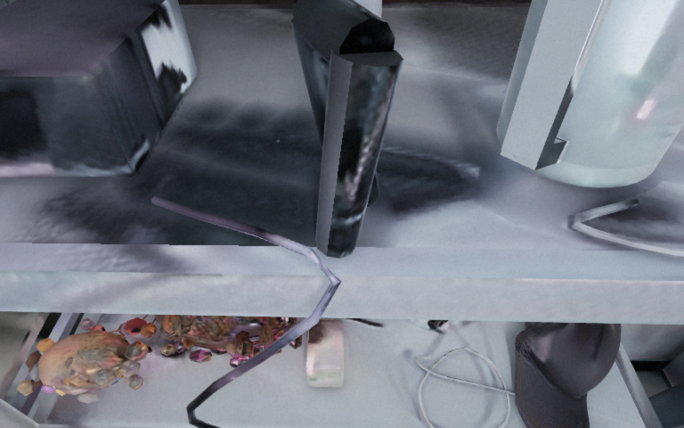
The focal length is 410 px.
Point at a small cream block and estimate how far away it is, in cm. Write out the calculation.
Pixel: (329, 370)
Endpoints: (324, 319), (324, 386)
Span in the image = 386 − 319 = 67 px
Actual span ≈ 10.2 cm
Distance from the camera = focal length × actual span / span in the image = 410 × 10.2 / 67 = 62.4 cm
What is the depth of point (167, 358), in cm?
68.8
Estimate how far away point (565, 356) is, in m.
0.592
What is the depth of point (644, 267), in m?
0.289
